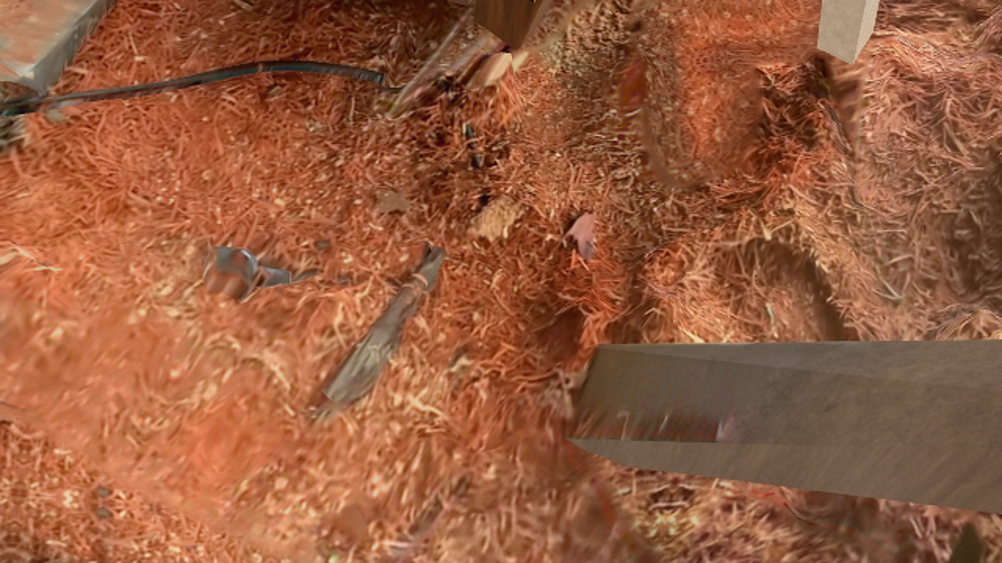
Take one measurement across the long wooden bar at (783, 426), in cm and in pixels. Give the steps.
True size ≈ 12.5 cm
Endpoints: (783, 342), (783, 486)
Size in pixels = 486 − 342 = 144 px
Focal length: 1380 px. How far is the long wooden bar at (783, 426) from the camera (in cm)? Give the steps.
Distance = focal length × true size / size in pixels = 1380 × 12.5 / 144 = 119.8 cm
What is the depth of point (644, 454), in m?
1.32
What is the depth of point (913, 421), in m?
1.04
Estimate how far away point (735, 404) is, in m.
1.21
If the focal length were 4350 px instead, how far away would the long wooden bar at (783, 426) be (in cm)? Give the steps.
Distance = focal length × true size / size in pixels = 4350 × 12.5 / 144 = 377.6 cm
